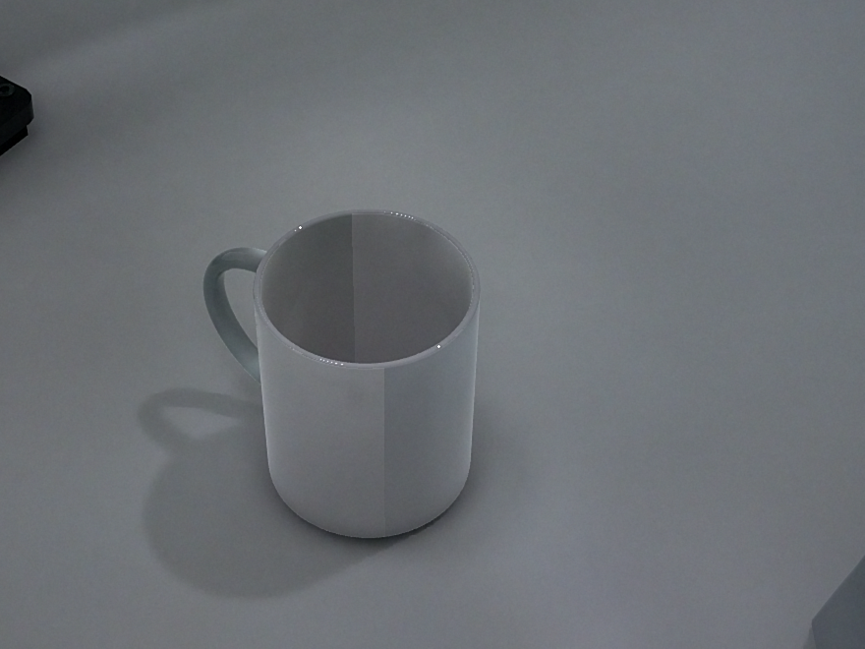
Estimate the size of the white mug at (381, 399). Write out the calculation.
Physical size ≈ 12.2 cm
Edge pixels: (316, 217), (425, 523)
Size in pixels = √((425 - 316)² + (523 - 217)²) = 325 px
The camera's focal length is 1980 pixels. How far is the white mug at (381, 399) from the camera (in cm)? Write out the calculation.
Depth = focal length · physical size / size in pixels = 1980 · 12.2 / 325 = 74.3 cm
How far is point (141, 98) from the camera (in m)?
0.934
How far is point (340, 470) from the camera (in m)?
0.717
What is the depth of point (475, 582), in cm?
73.1
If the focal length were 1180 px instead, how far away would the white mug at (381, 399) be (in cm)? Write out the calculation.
Depth = focal length · physical size / size in pixels = 1180 · 12.2 / 325 = 44.3 cm
